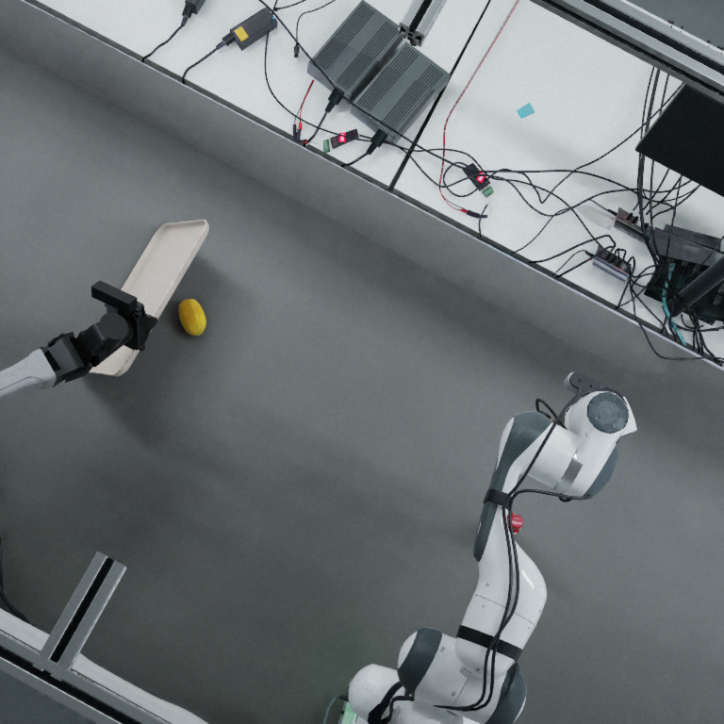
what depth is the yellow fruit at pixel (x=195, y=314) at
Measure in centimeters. around 300 centimeters
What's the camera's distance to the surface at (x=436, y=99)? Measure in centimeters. around 326 centimeters
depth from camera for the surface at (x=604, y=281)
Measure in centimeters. around 317 centimeters
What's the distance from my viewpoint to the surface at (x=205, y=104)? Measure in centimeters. around 316 centimeters
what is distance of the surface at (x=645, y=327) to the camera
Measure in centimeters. around 315 centimeters
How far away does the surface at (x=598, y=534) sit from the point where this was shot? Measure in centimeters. around 303 centimeters
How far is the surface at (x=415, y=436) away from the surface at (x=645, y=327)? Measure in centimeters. around 59 centimeters
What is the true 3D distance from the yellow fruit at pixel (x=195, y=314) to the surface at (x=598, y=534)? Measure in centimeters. around 99 centimeters
